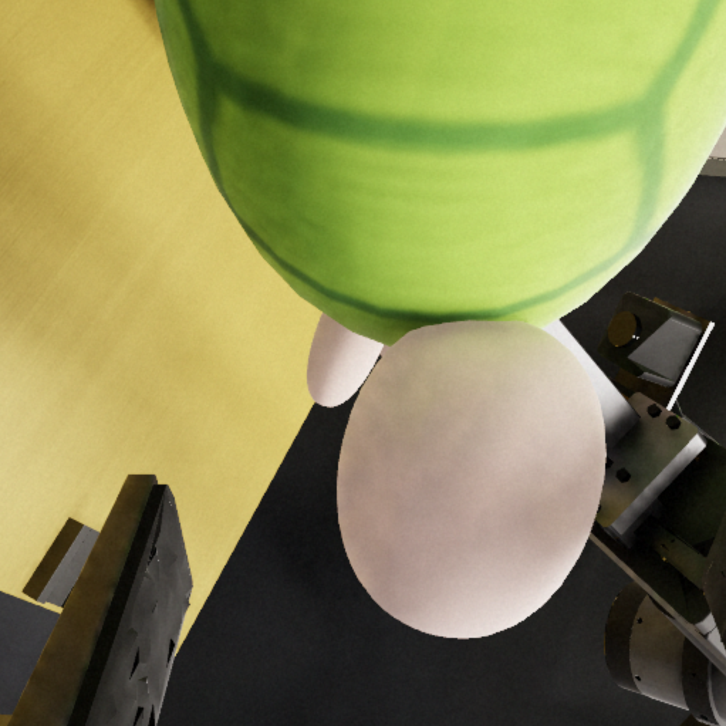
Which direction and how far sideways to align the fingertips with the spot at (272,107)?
2.4 centimeters to the left

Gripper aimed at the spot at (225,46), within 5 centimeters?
No

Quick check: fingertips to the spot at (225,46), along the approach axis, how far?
2.1 centimeters

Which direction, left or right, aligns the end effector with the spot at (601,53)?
Right

